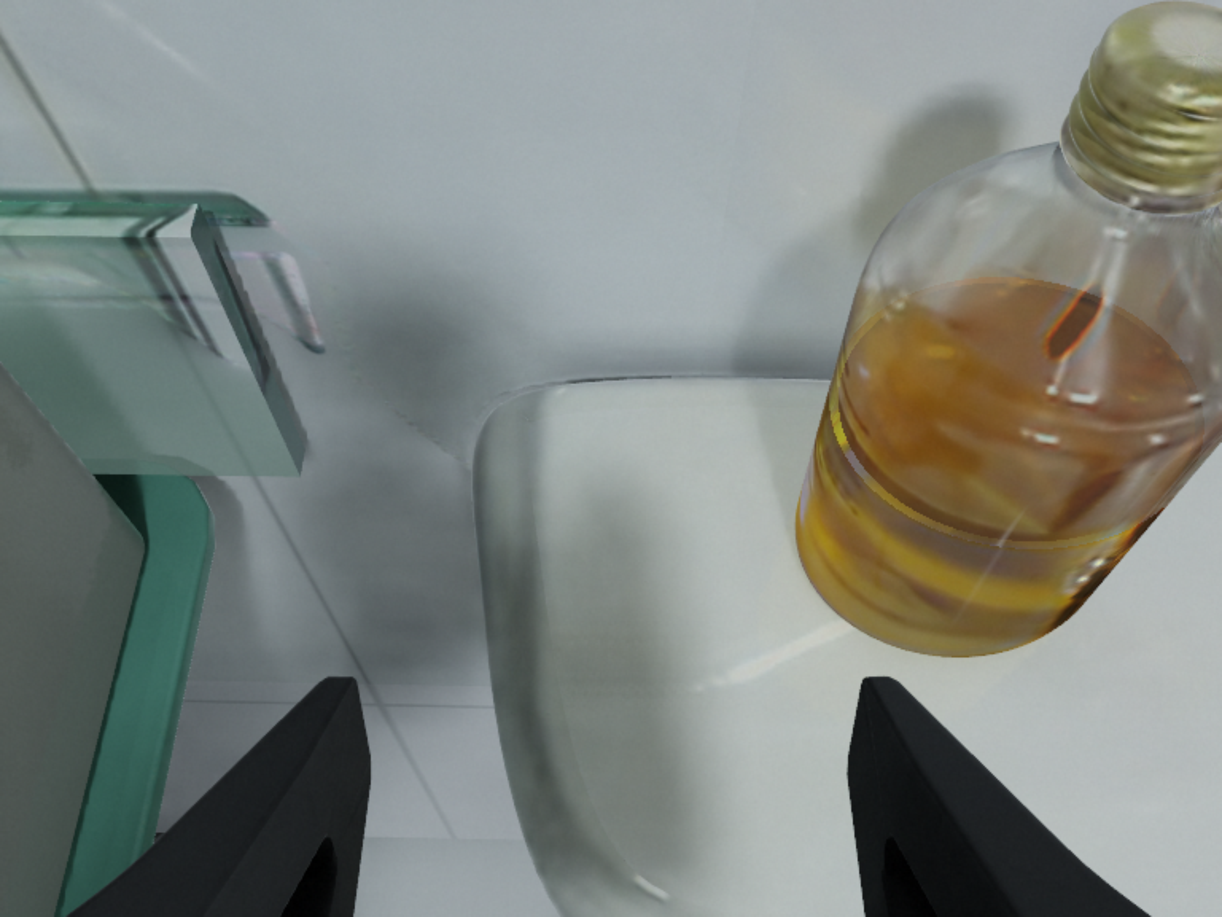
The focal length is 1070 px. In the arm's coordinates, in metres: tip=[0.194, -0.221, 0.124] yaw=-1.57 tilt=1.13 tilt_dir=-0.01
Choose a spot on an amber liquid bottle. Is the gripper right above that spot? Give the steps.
Amber liquid bottle: pixel (918, 532)
Spot straight below the gripper: below the picture
Error right in the picture ≈ 0.065 m
Error up in the picture ≈ 0.067 m
Picture right, in the arm's axes = (cos(yaw), sin(yaw)) = (cos(-1.57), sin(-1.57)) = (0.001, -1.000)
Picture up, in the arm's axes = (-sin(yaw), cos(yaw)) = (1.000, 0.001)
Move = error right × picture right + error up × picture up = 0.065 × (0.001, -1.000) + 0.067 × (1.000, 0.001) = (0.067, -0.065) m
New position = tip + move = (0.194, -0.221) + (0.067, -0.065) = (0.261, -0.286) m
Length of the move = √(0.067² + (-0.065)²) = 0.093 m
Lined up (within 0.02 m)? 0.093 ≥ 0.02, so no
